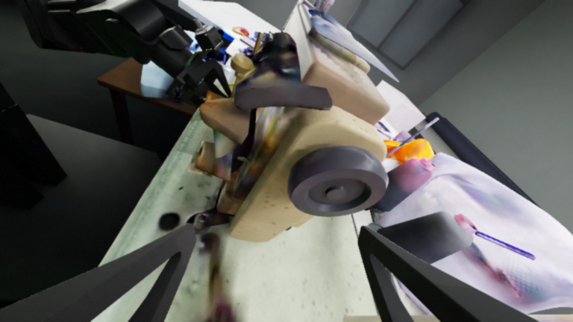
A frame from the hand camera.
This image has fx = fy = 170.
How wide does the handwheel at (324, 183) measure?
8.4 centimetres

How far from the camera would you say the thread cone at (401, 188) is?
37.0 centimetres

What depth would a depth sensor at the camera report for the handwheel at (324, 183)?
15.4 centimetres

